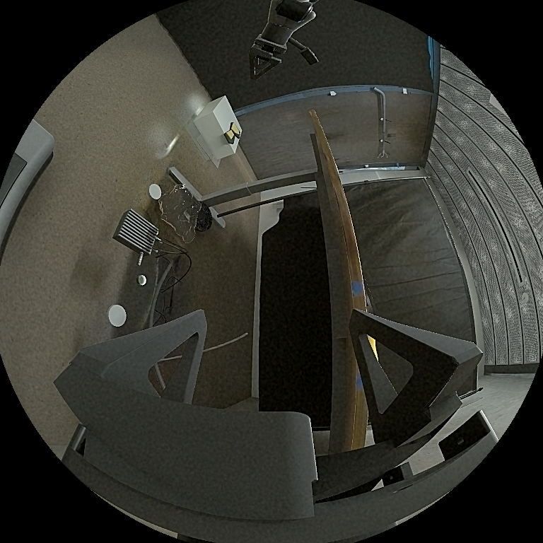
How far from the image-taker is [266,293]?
1163 millimetres

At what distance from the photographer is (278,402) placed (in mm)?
930

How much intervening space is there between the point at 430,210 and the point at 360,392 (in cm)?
138.2

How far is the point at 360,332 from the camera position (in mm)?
99

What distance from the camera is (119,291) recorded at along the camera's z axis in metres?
0.647

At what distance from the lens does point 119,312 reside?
388mm

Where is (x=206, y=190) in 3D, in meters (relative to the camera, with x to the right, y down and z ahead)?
(-0.493, -0.610, 1.331)

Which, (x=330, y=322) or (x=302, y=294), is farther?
(x=302, y=294)

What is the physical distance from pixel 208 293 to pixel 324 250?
810 mm

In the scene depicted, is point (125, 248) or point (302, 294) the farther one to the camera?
point (302, 294)

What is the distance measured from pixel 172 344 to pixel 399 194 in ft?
5.094

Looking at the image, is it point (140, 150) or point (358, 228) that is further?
point (358, 228)

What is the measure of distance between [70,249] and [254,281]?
173.8 cm

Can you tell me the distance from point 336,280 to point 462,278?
3.354 feet

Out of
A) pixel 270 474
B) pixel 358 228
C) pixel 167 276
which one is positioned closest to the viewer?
pixel 270 474

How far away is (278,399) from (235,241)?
133.0cm

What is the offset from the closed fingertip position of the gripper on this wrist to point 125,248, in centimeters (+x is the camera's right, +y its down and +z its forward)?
(-64.8, -13.0, 57.8)

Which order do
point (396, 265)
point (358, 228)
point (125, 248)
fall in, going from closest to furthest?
point (125, 248), point (396, 265), point (358, 228)

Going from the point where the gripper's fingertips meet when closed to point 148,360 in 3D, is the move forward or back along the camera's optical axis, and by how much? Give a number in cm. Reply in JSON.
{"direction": "back", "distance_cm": 5.9}

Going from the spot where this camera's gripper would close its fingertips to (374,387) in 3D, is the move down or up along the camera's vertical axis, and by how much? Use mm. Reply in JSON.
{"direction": "down", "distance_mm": 30}

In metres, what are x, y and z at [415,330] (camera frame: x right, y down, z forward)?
(0.058, 0.024, 0.062)

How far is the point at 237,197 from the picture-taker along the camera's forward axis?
3.878 ft

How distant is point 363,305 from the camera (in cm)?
32.3

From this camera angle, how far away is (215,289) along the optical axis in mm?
1360

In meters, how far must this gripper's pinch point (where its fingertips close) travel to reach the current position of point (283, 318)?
1.006

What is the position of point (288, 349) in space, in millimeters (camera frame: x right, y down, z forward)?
(96, 432, 1019)

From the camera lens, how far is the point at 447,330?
0.761 meters
